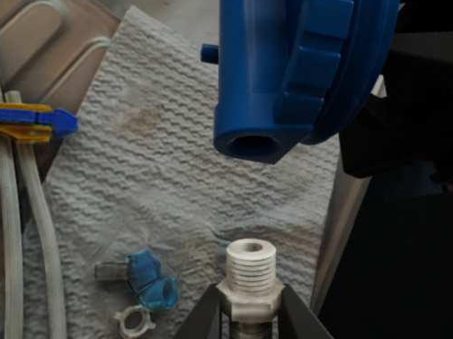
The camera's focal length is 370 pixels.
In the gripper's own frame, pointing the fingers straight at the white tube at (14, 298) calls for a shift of 0.13 m left and 0.07 m down.
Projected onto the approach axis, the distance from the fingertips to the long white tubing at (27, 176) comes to 0.12 m.
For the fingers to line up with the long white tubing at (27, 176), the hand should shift 0.13 m left.
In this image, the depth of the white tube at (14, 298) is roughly 0.21 m.
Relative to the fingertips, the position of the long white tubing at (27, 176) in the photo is higher.
